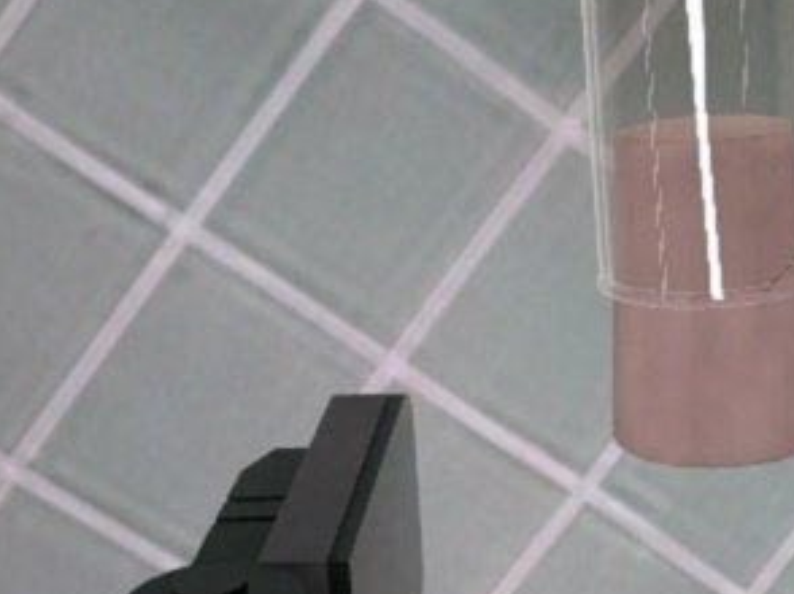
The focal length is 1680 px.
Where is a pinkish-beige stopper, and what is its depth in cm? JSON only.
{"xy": [722, 382], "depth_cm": 13.8}
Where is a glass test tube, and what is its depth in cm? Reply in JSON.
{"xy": [714, 31], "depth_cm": 13.2}
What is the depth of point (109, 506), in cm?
26.7
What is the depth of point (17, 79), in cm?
25.0
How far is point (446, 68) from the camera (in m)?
0.262
